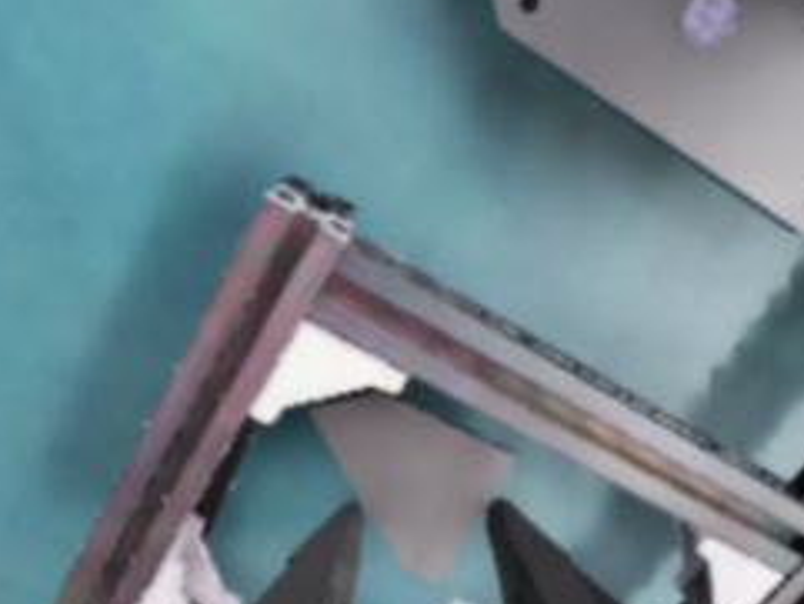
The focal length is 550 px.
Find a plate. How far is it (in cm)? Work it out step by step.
Position in the image: (422, 515)
Endpoints: (317, 425), (476, 521)
Span in pixels = sqrt((476 - 317)^2 + (521 - 425)^2) = 186 px
Real span: about 5.5 cm
Depth = focal length * real span / span in pixels = 550 * 5.5 / 186 = 16.3 cm
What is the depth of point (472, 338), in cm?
12.6
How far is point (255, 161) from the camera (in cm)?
15.7
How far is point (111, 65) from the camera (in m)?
0.149
